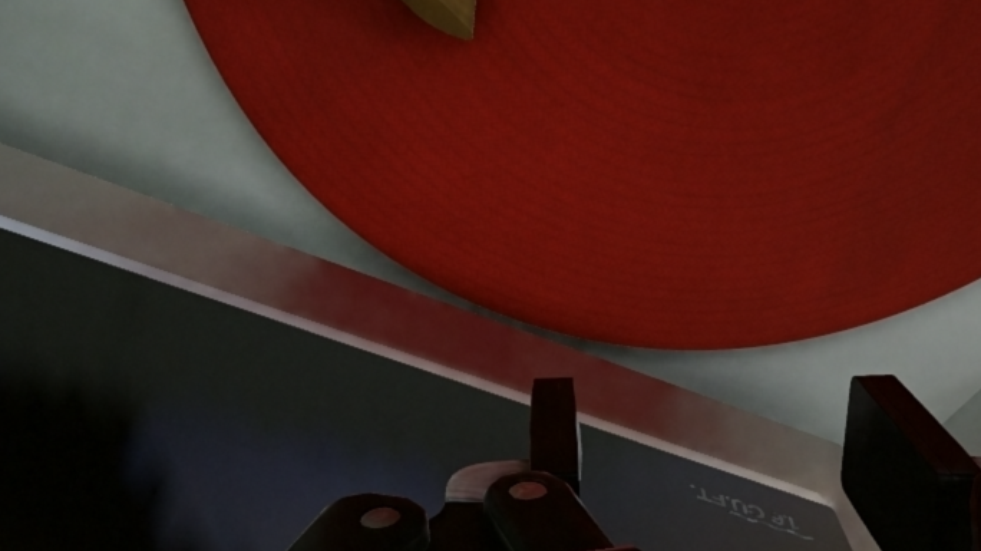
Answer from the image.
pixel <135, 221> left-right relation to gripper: Left.
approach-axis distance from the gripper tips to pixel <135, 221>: 15.2 cm.
